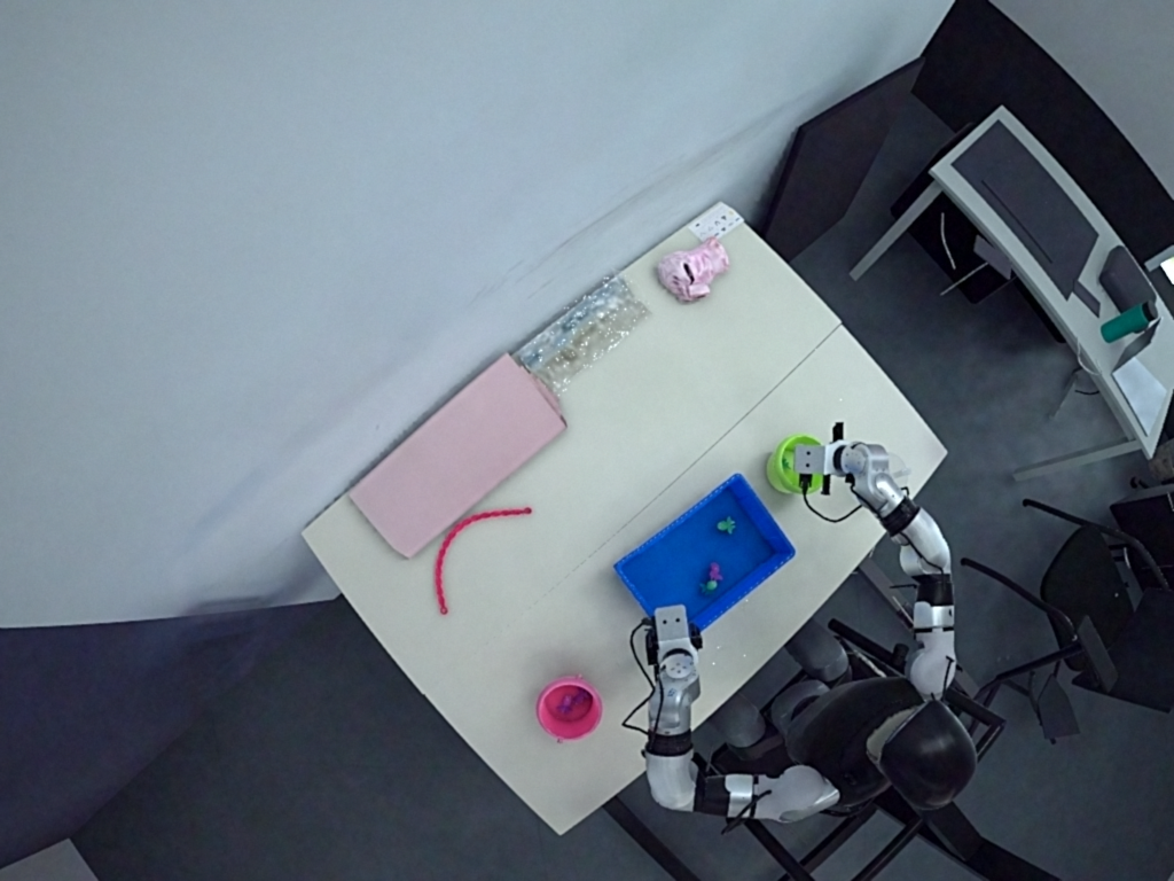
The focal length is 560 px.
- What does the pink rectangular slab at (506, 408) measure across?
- 18.2 cm
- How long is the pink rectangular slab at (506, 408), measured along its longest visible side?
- 42.7 cm
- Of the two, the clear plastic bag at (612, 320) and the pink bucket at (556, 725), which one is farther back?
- the clear plastic bag
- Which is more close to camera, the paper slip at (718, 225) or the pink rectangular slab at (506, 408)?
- the pink rectangular slab
